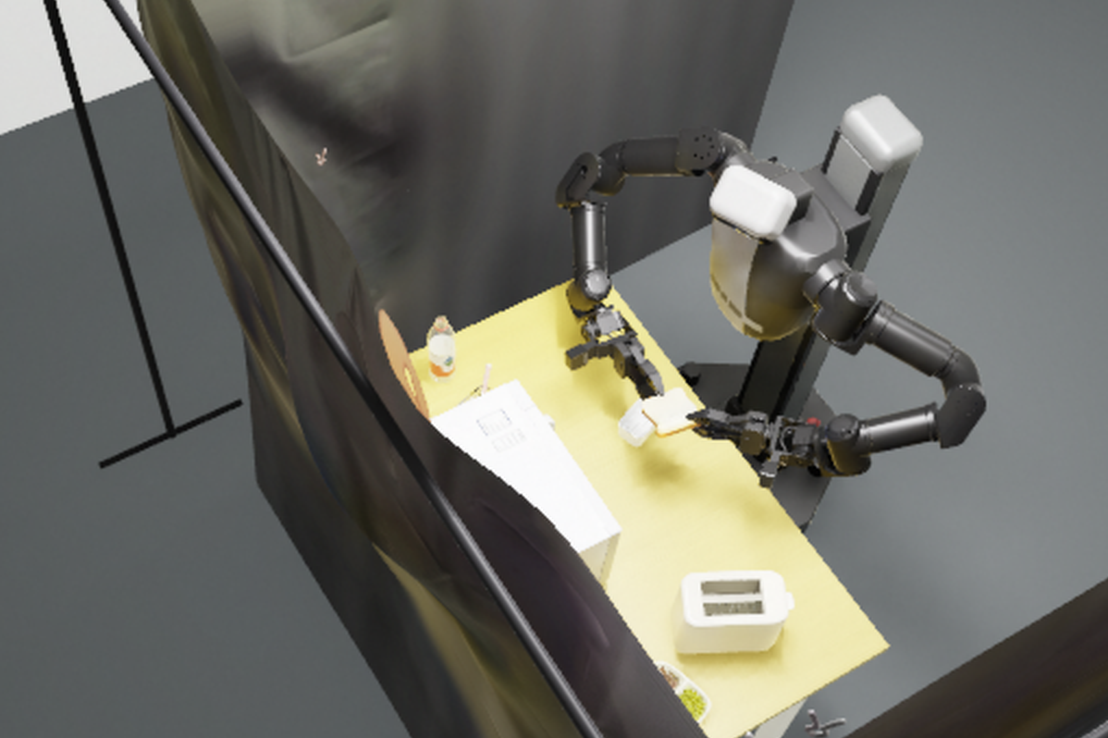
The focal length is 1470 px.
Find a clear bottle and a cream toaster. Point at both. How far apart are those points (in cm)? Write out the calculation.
Clear bottle: pixel (445, 360), depth ≈ 338.7 cm
Cream toaster: pixel (752, 617), depth ≈ 307.0 cm
Gap in the image plane ≈ 87.3 cm
Depth gap = 338.7 − 307.0 = 31.7 cm
Total distance = √(gap in the image plane² + depth gap²) = √(87.3² + 31.7²) = 92.9 cm
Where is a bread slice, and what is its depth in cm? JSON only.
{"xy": [660, 412], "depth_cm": 317.0}
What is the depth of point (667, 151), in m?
3.184
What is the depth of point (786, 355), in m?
3.585
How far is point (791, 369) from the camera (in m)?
3.600
